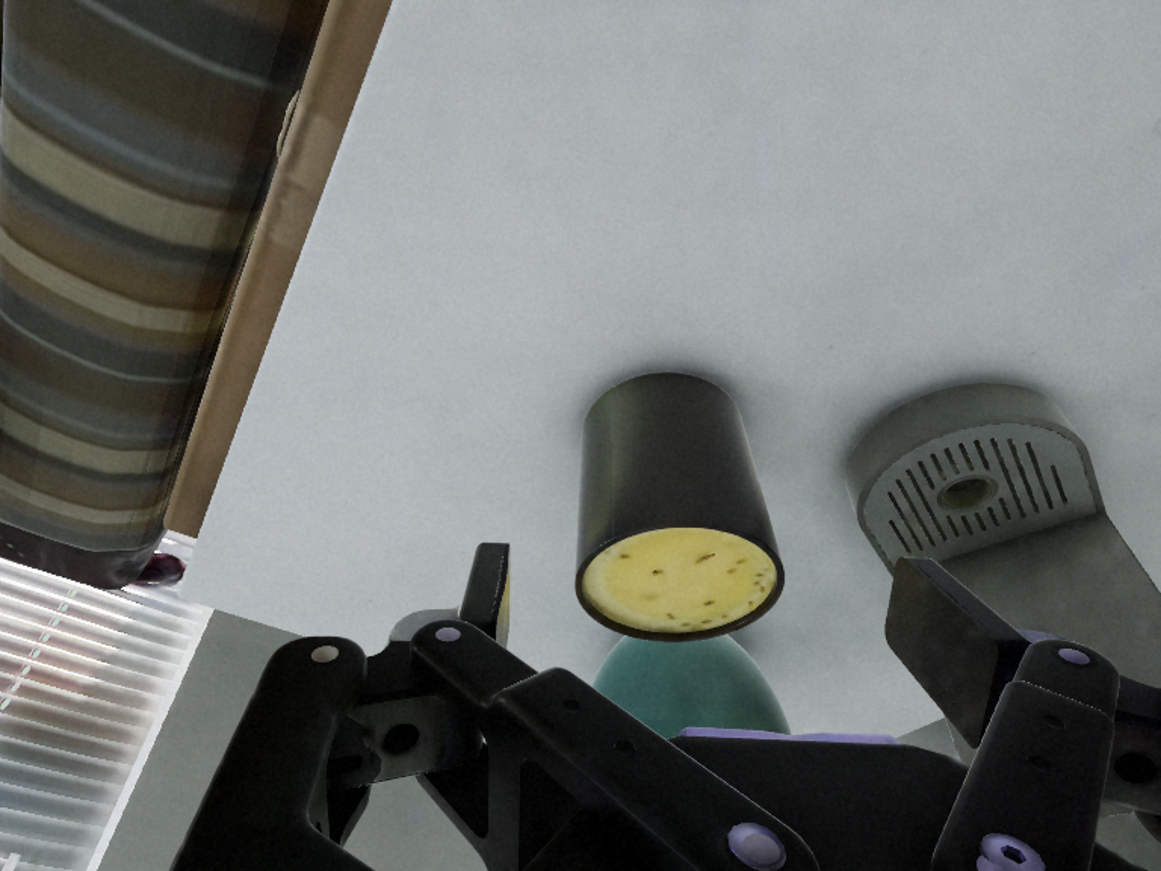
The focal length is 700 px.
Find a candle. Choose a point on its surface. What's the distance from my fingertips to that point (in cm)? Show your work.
Where the fingertips would meet: at (687, 560), depth: about 17.1 cm
Candle: at (671, 478), depth: about 28.8 cm
Forward = object depth - fingertip depth = 28.8 - 17.1 = 11.7 cm
Right of the fingertips: about 1.8 cm
Down from the fingertips: about -1.3 cm
Straight-line distance = sqrt(forward^2 + right^2 + down^2) = sqrt(11.7^2 + 1.8^2 + (-1.3)^2) = 11.9 cm
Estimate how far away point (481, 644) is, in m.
0.110
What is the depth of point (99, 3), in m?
0.289
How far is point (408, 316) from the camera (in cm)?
33.2
